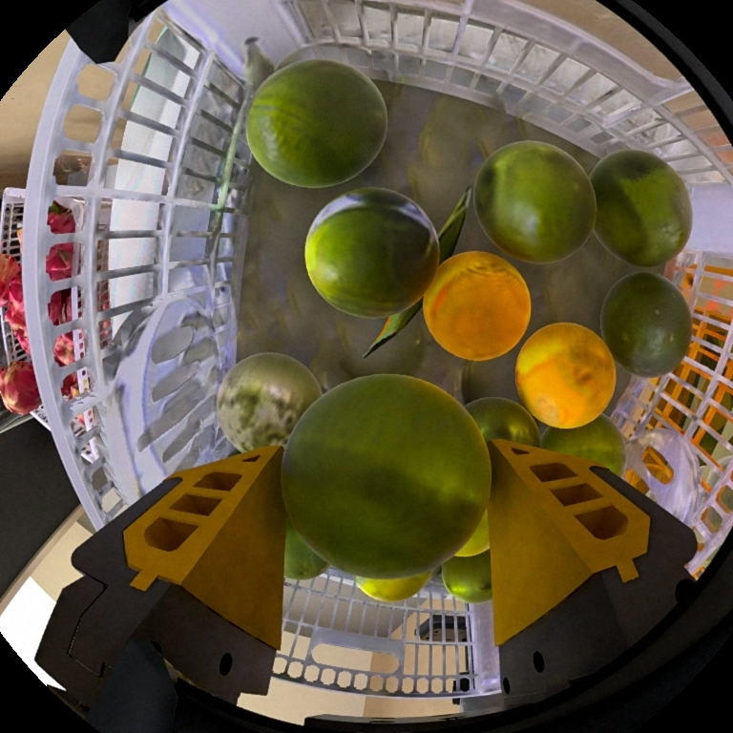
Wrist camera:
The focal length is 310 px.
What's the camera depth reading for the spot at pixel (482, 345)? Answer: 123 mm
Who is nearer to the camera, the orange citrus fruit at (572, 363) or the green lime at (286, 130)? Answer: the green lime
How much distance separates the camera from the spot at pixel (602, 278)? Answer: 145 mm
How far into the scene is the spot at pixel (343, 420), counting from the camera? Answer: 70 mm
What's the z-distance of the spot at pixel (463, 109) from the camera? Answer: 122 mm
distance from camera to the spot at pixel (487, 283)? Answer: 114 mm
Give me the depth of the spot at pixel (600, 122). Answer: 89 mm
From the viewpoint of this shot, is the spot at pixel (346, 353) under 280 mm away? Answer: yep
